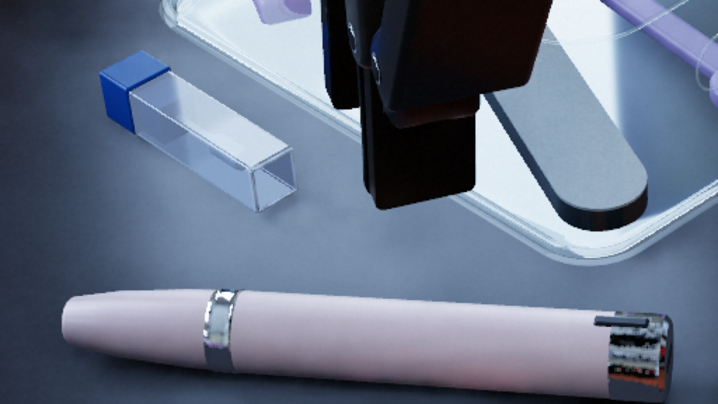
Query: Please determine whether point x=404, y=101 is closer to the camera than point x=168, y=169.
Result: Yep.
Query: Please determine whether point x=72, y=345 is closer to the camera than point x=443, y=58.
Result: Nope.
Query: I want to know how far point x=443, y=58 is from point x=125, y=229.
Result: 20.4 centimetres.
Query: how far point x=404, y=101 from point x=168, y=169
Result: 20.2 centimetres.
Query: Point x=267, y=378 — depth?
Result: 59.4 centimetres.
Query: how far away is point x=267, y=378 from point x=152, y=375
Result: 2.7 centimetres.
